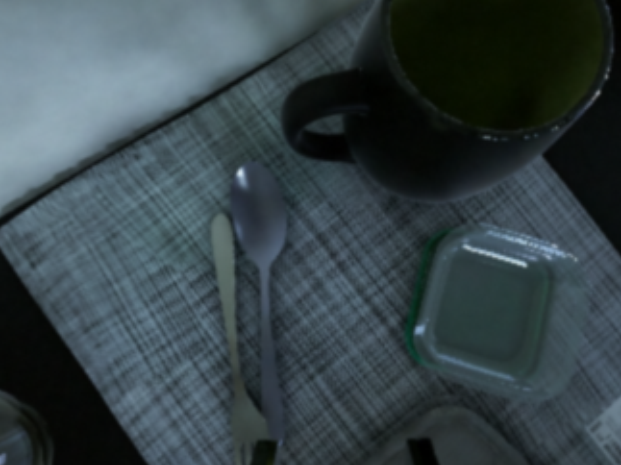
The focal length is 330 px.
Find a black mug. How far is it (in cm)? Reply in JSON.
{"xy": [433, 75], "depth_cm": 21.7}
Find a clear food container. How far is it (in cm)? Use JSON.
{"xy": [500, 312], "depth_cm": 21.6}
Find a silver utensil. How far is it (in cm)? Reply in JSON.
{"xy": [254, 231], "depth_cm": 21.9}
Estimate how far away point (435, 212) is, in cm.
22.8
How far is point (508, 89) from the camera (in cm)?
19.3
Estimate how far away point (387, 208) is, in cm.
22.8
